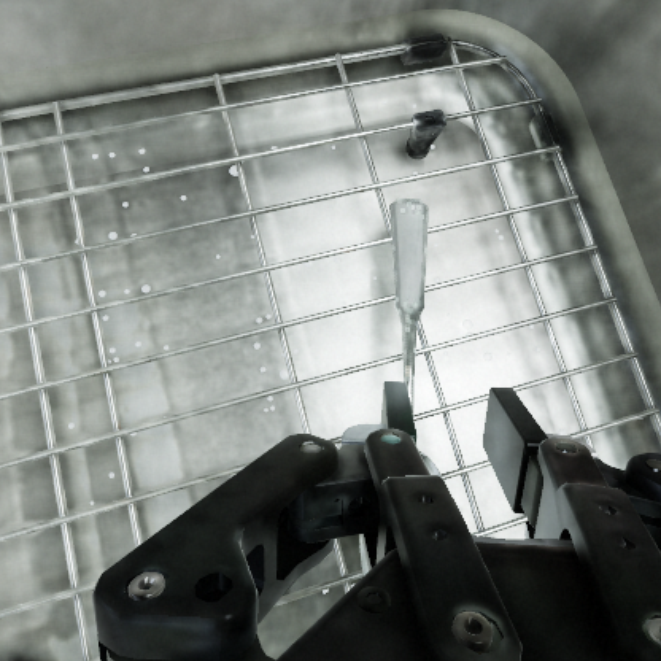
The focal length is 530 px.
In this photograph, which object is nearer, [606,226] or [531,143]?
[606,226]

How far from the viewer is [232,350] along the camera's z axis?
0.844ft

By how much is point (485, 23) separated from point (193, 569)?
0.29m

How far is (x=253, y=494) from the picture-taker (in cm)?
10.1

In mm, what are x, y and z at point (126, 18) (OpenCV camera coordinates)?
(-86, -132, 229)

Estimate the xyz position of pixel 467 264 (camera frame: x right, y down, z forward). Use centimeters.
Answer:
(7.2, -3.4, 27.2)

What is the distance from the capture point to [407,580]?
82 millimetres

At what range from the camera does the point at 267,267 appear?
0.23m

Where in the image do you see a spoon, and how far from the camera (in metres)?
(410, 297), 0.230 metres

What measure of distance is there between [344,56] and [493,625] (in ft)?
0.86

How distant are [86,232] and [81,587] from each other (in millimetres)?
158

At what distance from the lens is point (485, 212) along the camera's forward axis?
0.28 m

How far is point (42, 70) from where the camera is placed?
0.24 m

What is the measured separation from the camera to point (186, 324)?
25.8cm

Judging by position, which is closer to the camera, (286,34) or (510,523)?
(510,523)

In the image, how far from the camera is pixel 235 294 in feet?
0.86

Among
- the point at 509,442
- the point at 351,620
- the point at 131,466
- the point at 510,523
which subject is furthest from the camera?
the point at 131,466

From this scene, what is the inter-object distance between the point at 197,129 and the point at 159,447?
0.16 metres
